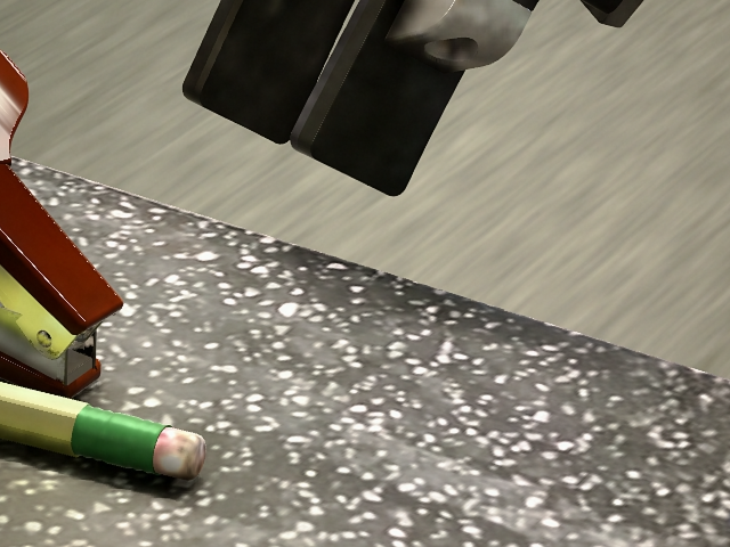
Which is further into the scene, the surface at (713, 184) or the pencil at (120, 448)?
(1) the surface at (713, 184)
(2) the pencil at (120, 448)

1

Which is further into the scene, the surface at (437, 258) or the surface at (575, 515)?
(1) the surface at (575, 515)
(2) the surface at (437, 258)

2

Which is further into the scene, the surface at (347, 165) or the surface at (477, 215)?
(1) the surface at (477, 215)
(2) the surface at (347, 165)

1

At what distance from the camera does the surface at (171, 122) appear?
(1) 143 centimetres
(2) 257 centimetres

2

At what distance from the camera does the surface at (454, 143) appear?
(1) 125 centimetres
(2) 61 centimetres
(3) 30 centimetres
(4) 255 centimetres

4

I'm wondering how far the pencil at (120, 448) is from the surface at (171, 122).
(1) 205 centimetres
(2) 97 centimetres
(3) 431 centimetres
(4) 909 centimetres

1

